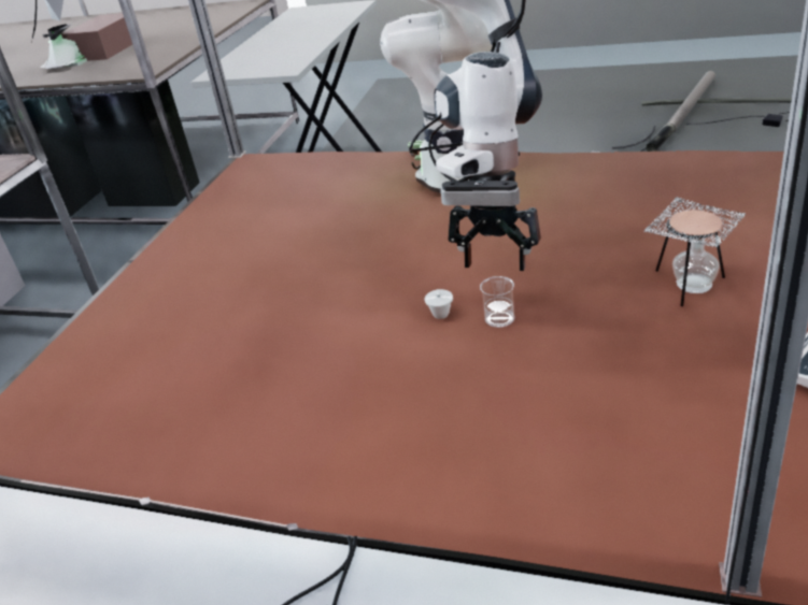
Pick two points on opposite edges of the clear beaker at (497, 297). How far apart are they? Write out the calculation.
Real span ~ 8.9 cm
Endpoints: (497, 276), (497, 326)
Span in pixels = 326 - 276 = 50 px
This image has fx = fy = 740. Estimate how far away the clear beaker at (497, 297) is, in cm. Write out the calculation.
Depth = focal length * real span / span in pixels = 740 * 8.9 / 50 = 131.7 cm
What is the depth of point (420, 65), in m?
1.587
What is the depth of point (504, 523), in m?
0.959
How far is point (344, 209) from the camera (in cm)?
177.2
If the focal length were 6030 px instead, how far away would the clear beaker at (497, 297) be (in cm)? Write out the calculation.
Depth = focal length * real span / span in pixels = 6030 * 8.9 / 50 = 1073.3 cm
